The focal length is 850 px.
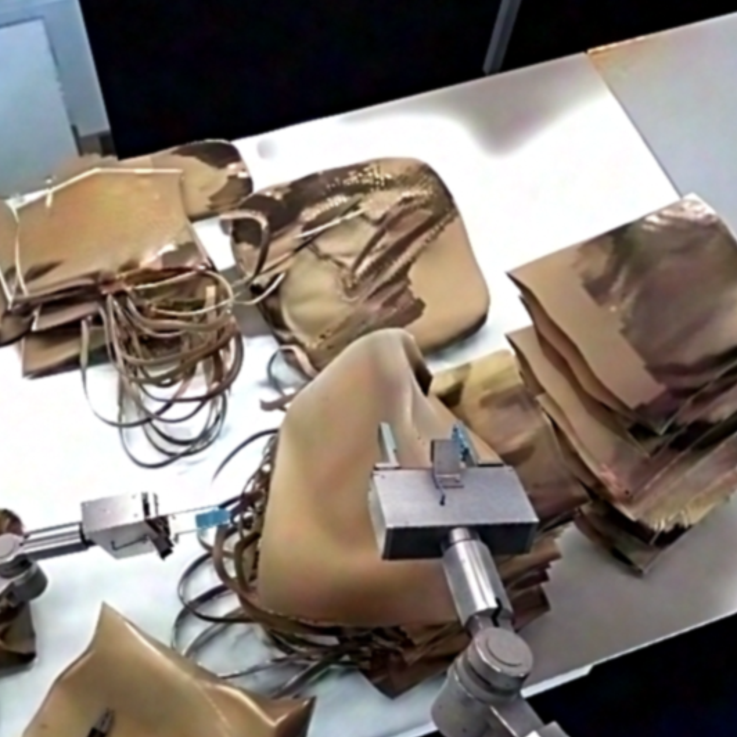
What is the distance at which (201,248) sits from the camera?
1572 millimetres

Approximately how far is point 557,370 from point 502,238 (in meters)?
0.423

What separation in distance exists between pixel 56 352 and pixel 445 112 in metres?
0.950

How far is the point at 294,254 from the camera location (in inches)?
61.04

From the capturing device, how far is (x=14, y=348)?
4.912 ft

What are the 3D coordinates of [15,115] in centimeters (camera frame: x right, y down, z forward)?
(-62.8, -44.6, 150.7)

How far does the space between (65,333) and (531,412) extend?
83.3 centimetres

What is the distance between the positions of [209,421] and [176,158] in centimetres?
57.6

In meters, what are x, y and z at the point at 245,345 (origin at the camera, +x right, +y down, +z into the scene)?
(-0.226, -0.040, 1.548)

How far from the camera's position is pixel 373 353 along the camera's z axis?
3.513 feet

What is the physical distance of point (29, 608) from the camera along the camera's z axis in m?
1.261

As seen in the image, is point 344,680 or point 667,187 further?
point 667,187

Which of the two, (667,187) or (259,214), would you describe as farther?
(667,187)

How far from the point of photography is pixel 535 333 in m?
1.419

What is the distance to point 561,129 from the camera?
6.132 feet

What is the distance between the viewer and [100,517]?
1060 mm

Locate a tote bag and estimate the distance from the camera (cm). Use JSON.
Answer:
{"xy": [71, 238], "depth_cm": 154.5}

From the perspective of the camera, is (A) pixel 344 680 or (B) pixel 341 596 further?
(A) pixel 344 680
